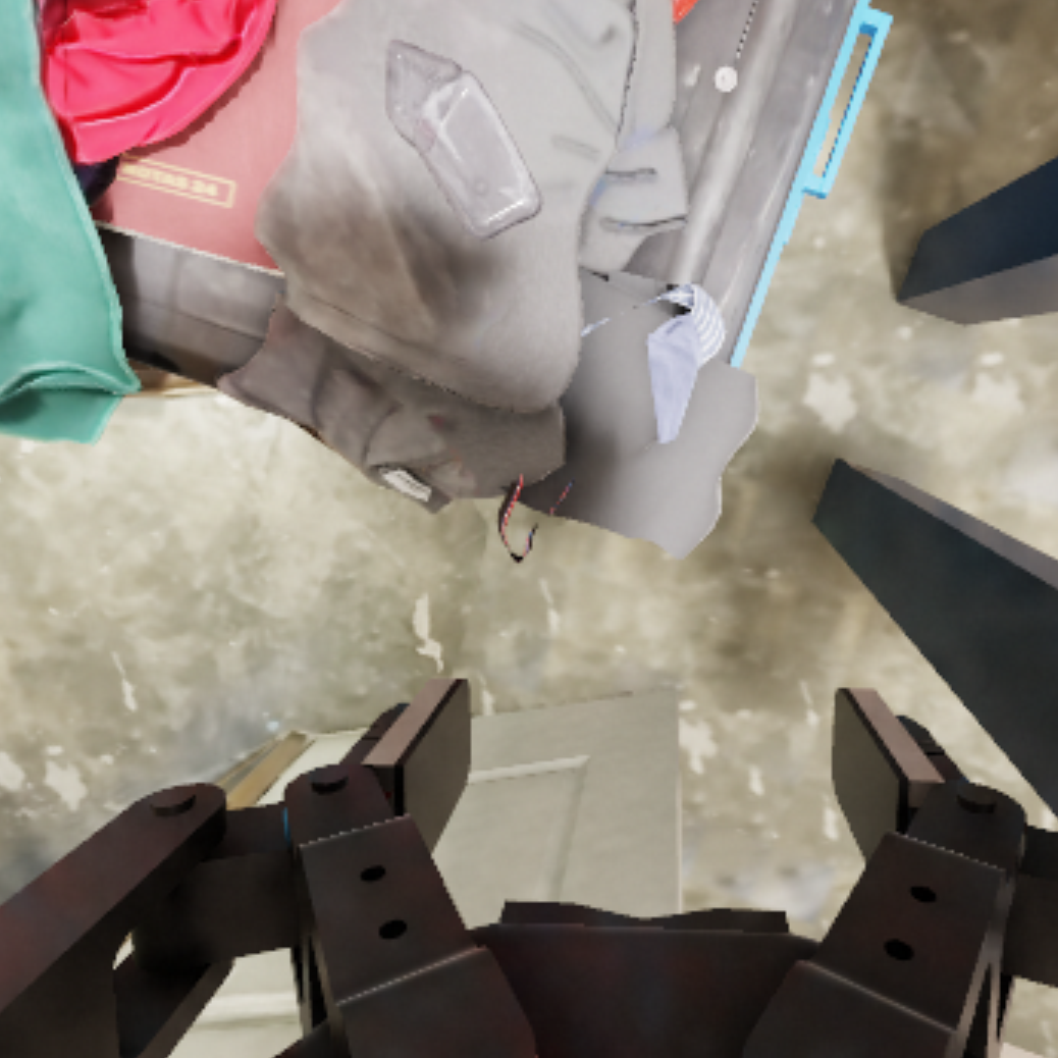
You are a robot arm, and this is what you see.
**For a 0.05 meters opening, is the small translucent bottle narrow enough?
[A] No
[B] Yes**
[B]

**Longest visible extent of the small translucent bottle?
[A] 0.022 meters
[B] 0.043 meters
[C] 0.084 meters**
[C]

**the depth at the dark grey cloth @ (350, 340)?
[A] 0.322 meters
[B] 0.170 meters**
[A]

